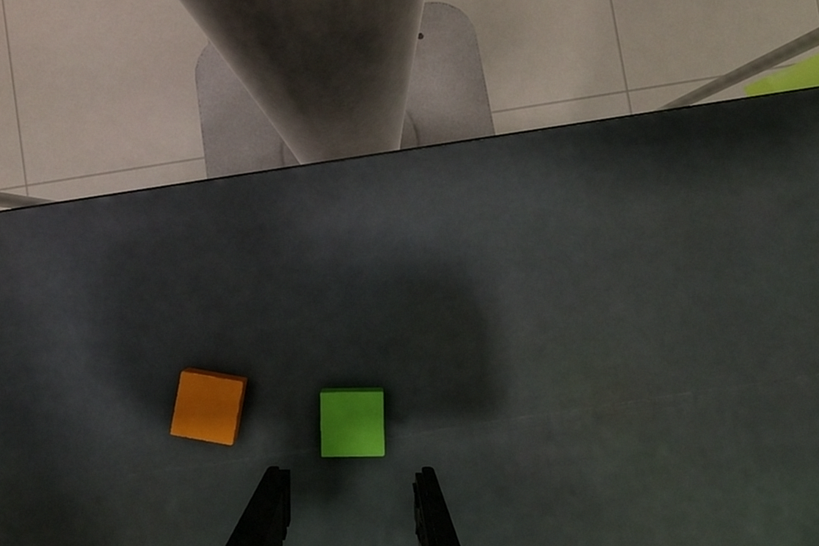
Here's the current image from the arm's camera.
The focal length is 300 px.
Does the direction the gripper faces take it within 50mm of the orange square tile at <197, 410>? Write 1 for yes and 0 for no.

0

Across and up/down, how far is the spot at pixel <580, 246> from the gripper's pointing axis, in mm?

right by 97mm, up by 76mm

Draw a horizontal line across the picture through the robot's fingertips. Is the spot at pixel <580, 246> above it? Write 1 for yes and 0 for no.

1

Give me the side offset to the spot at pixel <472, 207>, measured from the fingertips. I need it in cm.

right by 5.0cm

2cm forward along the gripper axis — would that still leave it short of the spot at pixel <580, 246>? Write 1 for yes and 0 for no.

1

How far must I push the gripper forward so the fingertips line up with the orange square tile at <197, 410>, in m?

0.030m

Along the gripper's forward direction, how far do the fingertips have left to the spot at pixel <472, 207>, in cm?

3.8cm

